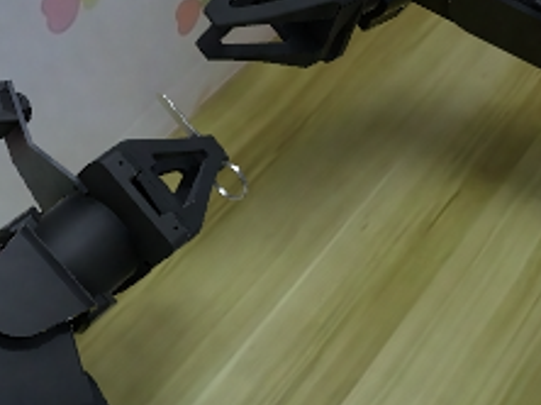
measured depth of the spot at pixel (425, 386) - 76.5 cm.
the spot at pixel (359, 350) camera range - 78.6 cm.
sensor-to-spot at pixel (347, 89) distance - 97.9 cm.
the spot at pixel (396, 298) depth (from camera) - 81.9 cm.
